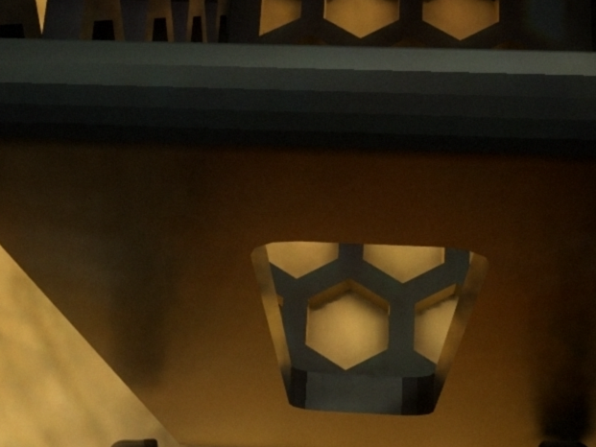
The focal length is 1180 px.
<question>How far away from the viewer does pixel [200, 417] sit in cm? A rough figure will do. Just the number.</question>
<answer>17</answer>
<question>Estimate the distance from the camera to pixel [8, 199]. Use cm. A rough figure will do. Just the number.</question>
<answer>8</answer>
<question>closer one? pixel [352, 67] / pixel [292, 311]</question>
<answer>pixel [352, 67]</answer>
<question>distance pixel [8, 199] and pixel [569, 190]
Use cm. A rough figure will do. Just the number.</question>
<answer>4</answer>
<question>Camera-to-pixel [569, 190] range in cm? A rough figure will do. Just the number.</question>
<answer>8</answer>
